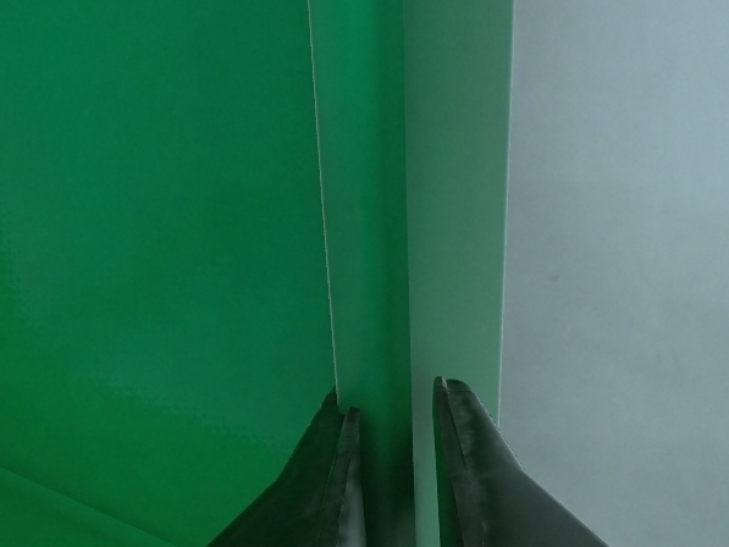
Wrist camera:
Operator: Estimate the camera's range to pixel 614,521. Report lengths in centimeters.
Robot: The camera is 33.9cm from pixel 614,521.
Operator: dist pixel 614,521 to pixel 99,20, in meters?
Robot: 0.247m or so.
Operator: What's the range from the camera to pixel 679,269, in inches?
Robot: Roughly 11.4in.
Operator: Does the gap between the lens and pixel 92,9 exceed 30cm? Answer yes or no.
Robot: no
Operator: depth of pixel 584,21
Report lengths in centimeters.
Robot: Maybe 27.2cm.
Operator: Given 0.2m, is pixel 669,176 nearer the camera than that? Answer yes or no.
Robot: no
